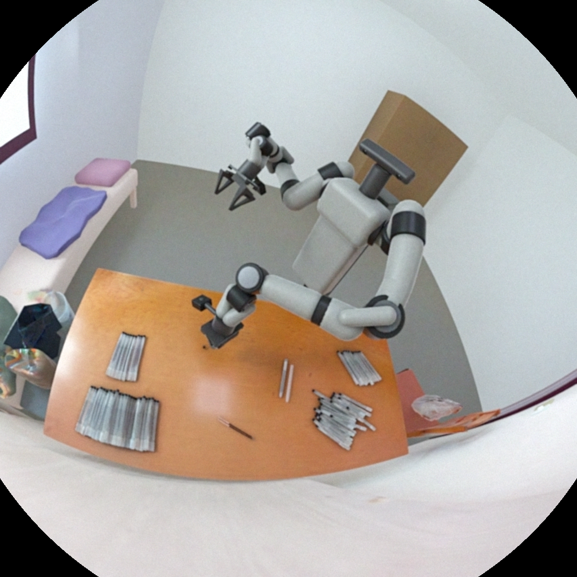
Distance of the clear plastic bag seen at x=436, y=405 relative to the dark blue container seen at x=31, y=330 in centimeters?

About 202.5 centimeters.

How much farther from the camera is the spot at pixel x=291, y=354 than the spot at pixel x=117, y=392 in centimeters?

About 31.0 centimeters.

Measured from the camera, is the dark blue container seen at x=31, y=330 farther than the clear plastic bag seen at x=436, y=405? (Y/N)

N.

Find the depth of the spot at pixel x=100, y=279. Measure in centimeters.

About 65.8 centimeters.

